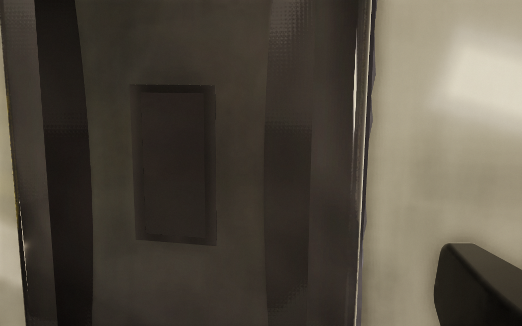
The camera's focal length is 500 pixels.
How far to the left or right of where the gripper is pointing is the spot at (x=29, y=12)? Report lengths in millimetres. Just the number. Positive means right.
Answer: -21
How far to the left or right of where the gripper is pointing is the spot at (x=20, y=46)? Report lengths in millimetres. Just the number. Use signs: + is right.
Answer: -22
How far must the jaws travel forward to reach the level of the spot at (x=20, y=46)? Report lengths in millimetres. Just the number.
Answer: 5
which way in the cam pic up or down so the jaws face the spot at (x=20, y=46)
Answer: up
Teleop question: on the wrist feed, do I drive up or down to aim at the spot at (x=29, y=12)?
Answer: up
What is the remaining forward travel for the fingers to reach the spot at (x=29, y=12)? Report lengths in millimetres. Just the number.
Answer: 6
